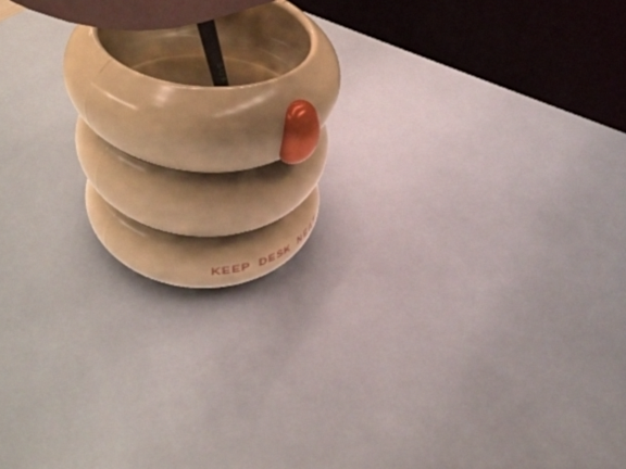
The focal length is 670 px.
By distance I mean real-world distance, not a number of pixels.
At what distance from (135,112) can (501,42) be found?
108.3 centimetres

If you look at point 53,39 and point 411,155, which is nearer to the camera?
point 411,155

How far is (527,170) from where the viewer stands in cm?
37.8

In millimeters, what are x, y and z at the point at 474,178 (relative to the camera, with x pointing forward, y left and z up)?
(367, -89, 31)

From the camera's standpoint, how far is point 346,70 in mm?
432

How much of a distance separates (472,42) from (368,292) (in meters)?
1.035

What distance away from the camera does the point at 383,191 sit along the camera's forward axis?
13.79 inches

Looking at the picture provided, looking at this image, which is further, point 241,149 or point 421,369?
point 421,369

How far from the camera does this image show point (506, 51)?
46.65 inches

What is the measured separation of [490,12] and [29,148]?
101.4cm

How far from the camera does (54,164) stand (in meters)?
0.335

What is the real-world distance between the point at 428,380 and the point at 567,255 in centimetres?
11.2

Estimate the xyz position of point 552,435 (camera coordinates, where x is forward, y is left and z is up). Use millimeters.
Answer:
(259, -93, -78)

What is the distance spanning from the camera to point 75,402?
0.245 meters

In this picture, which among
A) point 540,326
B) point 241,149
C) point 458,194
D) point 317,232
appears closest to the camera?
point 241,149

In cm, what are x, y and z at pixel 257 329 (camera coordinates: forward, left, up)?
(27.8, 2.3, -4.0)

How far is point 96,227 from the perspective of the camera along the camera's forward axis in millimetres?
279

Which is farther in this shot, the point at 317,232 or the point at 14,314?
the point at 317,232

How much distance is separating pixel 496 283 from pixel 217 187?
14.5 cm

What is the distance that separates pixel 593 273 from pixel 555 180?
69 millimetres

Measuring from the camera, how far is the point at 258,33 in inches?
11.78

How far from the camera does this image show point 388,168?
1.195 ft

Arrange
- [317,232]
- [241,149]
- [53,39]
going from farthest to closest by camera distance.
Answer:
[53,39], [317,232], [241,149]
